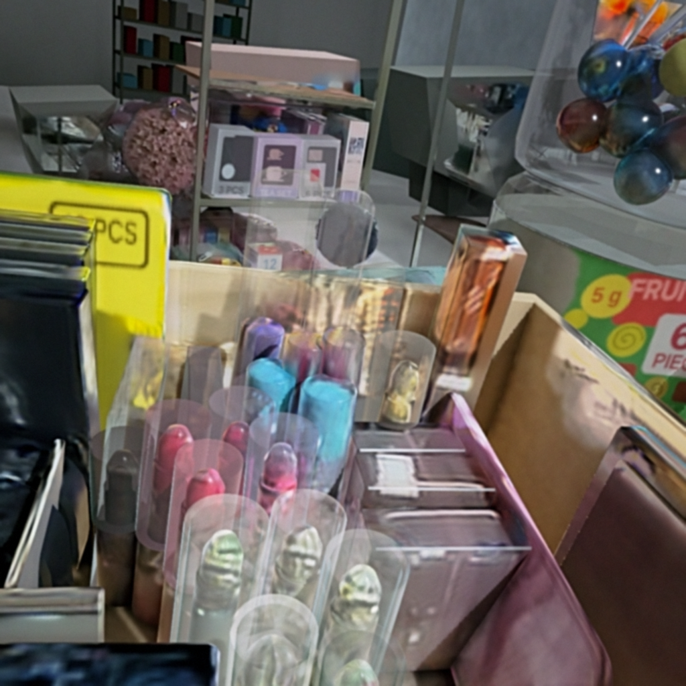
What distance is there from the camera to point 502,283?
8.88 inches

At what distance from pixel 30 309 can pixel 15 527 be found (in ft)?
0.174

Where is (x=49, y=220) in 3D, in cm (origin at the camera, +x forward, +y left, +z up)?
(19.0, 9.2, 3.8)

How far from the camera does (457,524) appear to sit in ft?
0.590

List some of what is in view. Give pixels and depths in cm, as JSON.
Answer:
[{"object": "clear cylinder", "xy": [279, 206], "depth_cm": 19.2}, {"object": "compact case", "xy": [15, 267], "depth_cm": 15.3}]

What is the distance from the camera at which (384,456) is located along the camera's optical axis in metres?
0.200

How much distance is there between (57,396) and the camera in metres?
0.167

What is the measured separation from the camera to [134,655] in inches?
3.59

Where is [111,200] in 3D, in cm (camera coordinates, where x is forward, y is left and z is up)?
(19.8, 7.6, 4.7)

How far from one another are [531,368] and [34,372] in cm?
20.3

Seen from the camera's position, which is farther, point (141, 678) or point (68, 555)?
point (68, 555)

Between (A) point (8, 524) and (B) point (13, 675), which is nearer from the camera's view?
(B) point (13, 675)

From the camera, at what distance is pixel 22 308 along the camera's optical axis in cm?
15.0

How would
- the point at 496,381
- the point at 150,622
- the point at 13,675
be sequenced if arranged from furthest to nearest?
1. the point at 496,381
2. the point at 150,622
3. the point at 13,675

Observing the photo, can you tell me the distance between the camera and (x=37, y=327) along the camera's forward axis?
153 millimetres

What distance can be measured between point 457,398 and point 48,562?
0.155 m

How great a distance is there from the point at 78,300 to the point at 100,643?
0.287ft

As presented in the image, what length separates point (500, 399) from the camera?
0.985 feet
